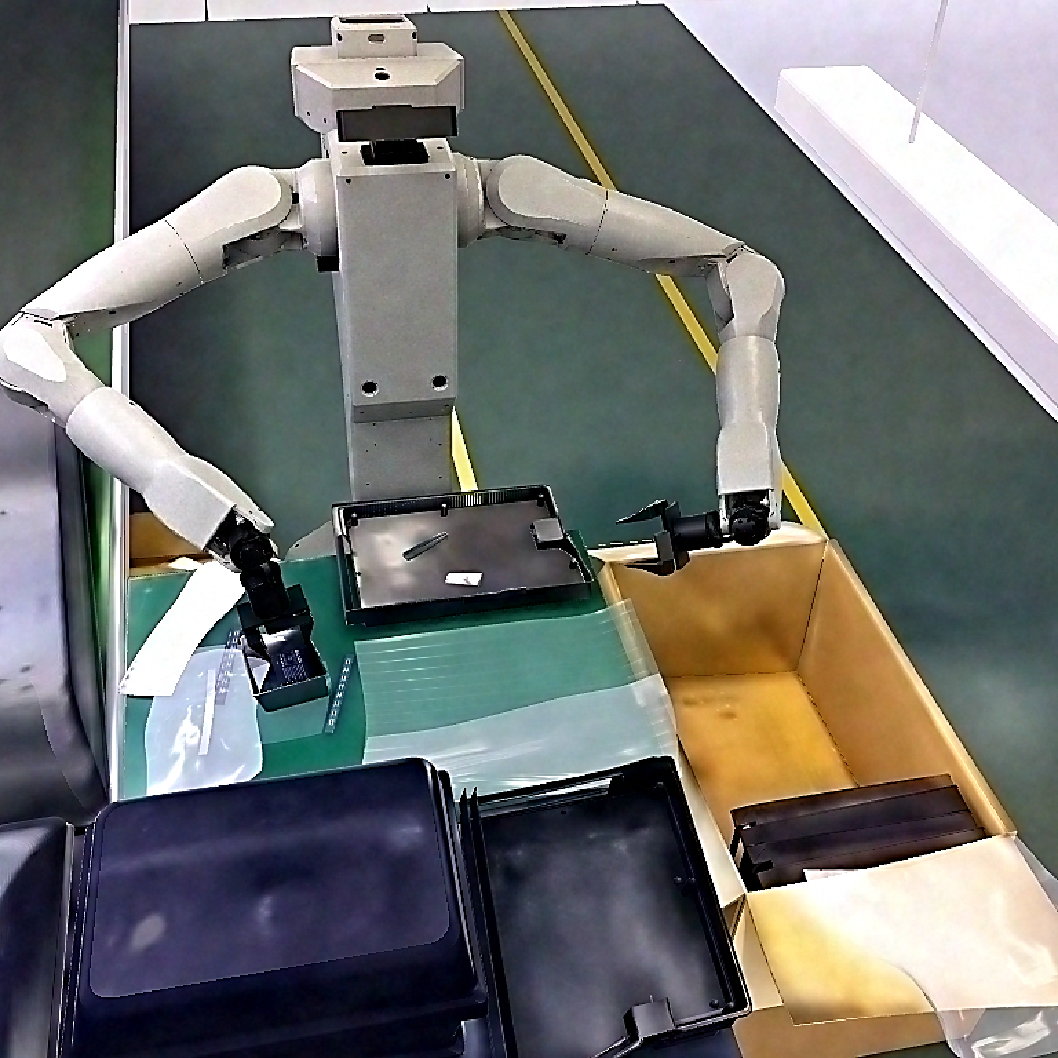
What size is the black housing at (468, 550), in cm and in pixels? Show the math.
Actual size ≈ 42.3 cm
Edge pixels: (337, 567), (571, 538)
Size in the image = √((571 − 337)² + (567 − 538)²) = 236 px
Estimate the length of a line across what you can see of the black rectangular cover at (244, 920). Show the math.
Actual size ≈ 46.7 cm
Edge pixels: (73, 946), (469, 887)
Size in the image = √((469 − 73)² + (946 − 887)²) = 400 px
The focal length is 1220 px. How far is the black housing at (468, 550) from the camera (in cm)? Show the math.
Distance from the camera = focal length × actual size ÷ size in the image = 1220 × 42.3 ÷ 236 = 218.7 cm
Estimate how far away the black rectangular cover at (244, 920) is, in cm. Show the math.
Distance from the camera = focal length × actual size ÷ size in the image = 1220 × 46.7 ÷ 400 = 142.4 cm
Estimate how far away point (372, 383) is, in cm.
215.1
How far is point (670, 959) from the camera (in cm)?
153.8
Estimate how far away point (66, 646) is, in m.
1.810
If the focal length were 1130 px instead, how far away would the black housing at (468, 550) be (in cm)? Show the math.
Distance from the camera = focal length × actual size ÷ size in the image = 1130 × 42.3 ÷ 236 = 202.5 cm
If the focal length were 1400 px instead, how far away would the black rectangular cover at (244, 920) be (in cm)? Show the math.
Distance from the camera = focal length × actual size ÷ size in the image = 1400 × 46.7 ÷ 400 = 163.5 cm
